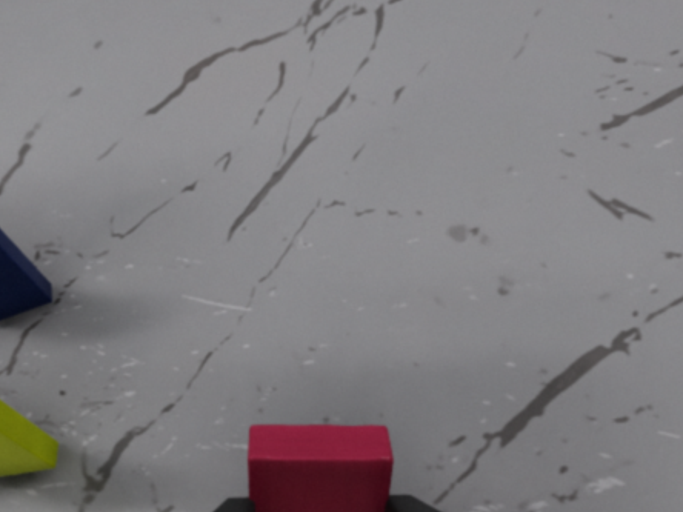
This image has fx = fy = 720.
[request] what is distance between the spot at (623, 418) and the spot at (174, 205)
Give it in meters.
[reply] 0.124 meters
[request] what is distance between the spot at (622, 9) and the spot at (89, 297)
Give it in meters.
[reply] 0.167 meters
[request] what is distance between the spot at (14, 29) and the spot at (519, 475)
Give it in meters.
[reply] 0.241 meters
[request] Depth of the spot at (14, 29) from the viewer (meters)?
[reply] 0.267 meters
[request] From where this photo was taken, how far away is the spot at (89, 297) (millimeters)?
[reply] 186 millimeters
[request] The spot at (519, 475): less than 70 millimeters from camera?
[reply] no
